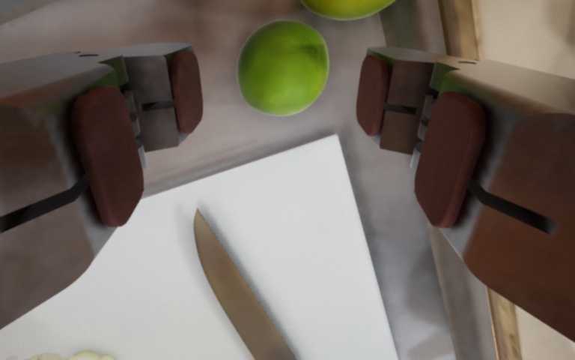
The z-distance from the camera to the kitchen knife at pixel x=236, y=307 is 24 cm.
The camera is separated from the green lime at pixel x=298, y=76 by 15 cm.
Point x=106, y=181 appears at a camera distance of 6 cm.
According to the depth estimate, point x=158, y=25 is 20 cm from the camera.
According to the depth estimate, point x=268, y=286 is 25 cm from the camera.
